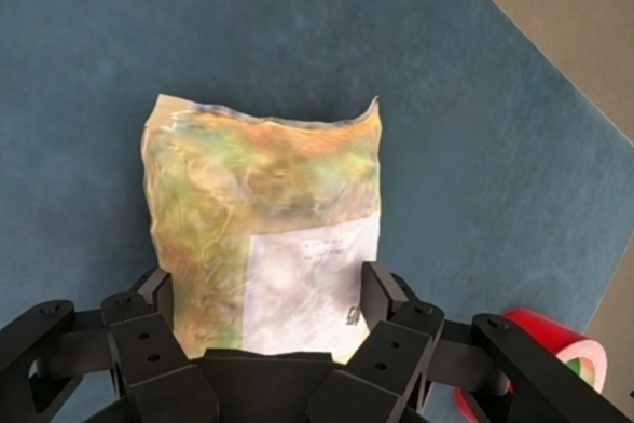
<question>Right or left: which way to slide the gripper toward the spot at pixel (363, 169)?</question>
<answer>Right.</answer>
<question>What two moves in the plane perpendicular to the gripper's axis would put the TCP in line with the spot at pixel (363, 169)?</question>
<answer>Right 0.037 meters, up 0.046 meters.</answer>
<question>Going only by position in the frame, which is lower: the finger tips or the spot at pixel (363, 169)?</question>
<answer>The finger tips.</answer>
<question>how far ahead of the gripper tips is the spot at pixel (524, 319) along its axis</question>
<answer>About 0.101 meters.</answer>
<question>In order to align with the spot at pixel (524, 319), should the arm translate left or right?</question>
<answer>Right.</answer>
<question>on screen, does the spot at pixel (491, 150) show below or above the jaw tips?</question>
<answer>Above.</answer>
